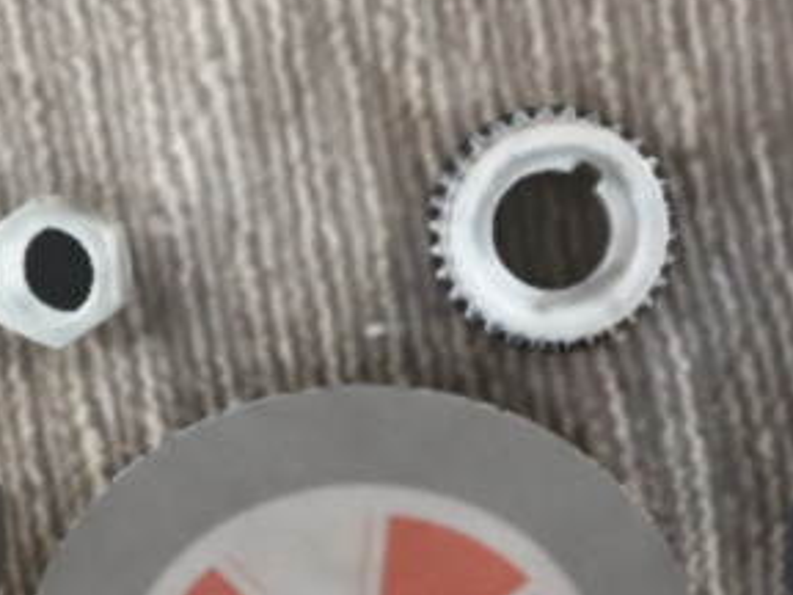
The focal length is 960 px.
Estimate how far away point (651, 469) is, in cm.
13.1
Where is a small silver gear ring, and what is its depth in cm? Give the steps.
Pixel: (557, 202)
Endpoints: (440, 173), (663, 284)
Span in pixels = √((663 − 440)² + (284 − 173)²) = 249 px
Physical span ≈ 3.4 cm
Distance from the camera = focal length × physical span ÷ span in pixels = 960 × 3.4 ÷ 249 = 13.1 cm
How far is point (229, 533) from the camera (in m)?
0.130
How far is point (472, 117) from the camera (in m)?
0.137
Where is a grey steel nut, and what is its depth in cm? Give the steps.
Pixel: (50, 243)
Endpoints: (15, 212), (96, 324)
Span in pixels = √((96 − 15)² + (324 − 212)²) = 138 px
Physical span ≈ 1.9 cm
Distance from the camera = focal length × physical span ÷ span in pixels = 960 × 1.9 ÷ 138 = 13.2 cm
